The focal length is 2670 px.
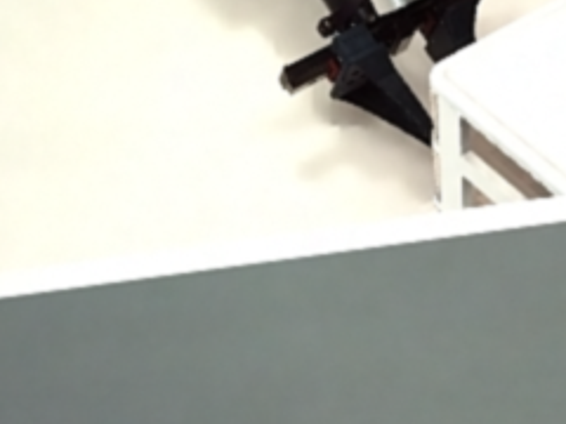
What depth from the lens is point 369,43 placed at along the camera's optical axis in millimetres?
1712

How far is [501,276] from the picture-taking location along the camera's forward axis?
1.250m

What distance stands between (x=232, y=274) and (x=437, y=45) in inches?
22.14

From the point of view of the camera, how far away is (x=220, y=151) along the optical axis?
1774 millimetres

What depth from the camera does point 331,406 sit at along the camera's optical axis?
4.258 ft

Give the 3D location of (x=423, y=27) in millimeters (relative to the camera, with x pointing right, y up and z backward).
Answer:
(92, 122, -1756)

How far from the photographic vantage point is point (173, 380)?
4.172ft

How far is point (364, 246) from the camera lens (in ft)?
4.024

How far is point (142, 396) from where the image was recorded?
4.189 feet

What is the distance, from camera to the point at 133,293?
122.8 cm

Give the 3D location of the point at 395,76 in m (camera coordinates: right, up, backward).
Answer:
(0.072, 0.087, -1.716)

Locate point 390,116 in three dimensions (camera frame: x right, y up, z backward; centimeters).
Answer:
(7.0, 6.2, -174.0)

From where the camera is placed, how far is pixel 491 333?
1.276 meters

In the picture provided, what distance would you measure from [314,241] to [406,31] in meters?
0.521
